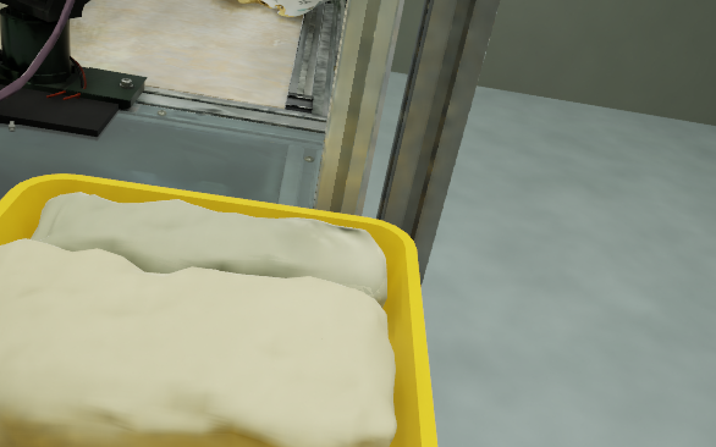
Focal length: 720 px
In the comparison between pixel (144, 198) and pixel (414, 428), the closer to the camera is pixel (414, 428).
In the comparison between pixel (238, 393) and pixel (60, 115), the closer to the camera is pixel (238, 393).
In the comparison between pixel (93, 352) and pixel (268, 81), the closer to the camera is pixel (93, 352).
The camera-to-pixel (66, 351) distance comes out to eleven inches.
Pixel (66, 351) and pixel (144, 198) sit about seven inches from each other.
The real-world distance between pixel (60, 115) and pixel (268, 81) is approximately eleven inches.
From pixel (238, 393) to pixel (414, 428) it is three inches.
